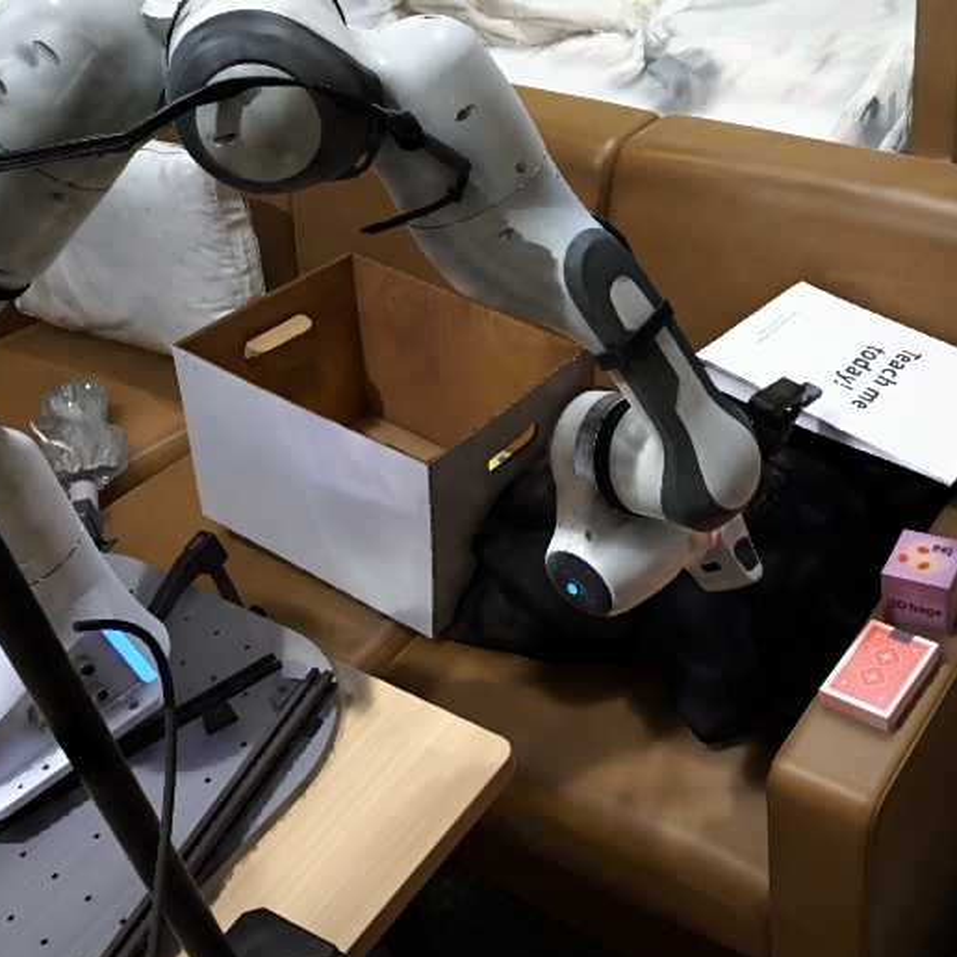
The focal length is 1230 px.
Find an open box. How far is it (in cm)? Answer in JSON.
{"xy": [446, 395], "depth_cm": 172.4}
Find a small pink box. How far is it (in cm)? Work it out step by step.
Pixel: (924, 586)
Edge pixels: (913, 624), (936, 536)
Size in pixels = sqrt((936 - 913)**2 + (624 - 536)**2) = 91 px
Real size ~ 8.3 cm
Depth = focal length * real size / size in pixels = 1230 * 8.3 / 91 = 112.2 cm
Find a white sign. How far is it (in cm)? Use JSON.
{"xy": [865, 384], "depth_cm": 128.5}
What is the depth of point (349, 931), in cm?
88.4
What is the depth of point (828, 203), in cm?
142.8
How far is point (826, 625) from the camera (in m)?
1.27
